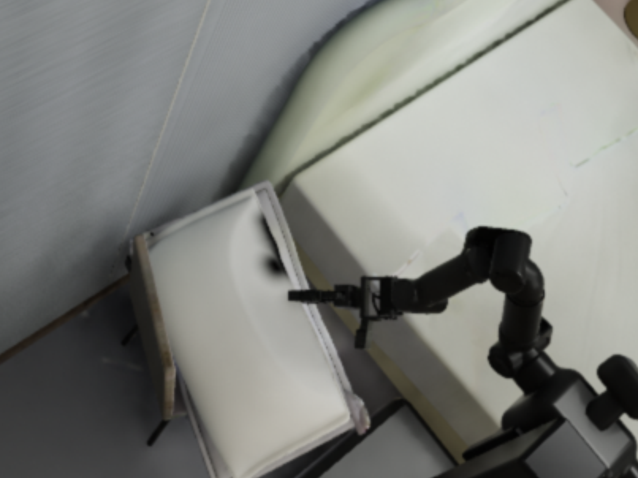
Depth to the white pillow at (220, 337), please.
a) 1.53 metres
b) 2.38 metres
b
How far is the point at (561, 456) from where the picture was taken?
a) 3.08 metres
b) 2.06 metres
b
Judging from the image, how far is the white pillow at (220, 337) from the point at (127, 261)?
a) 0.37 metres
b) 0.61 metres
a
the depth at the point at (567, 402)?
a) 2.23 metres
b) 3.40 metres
a
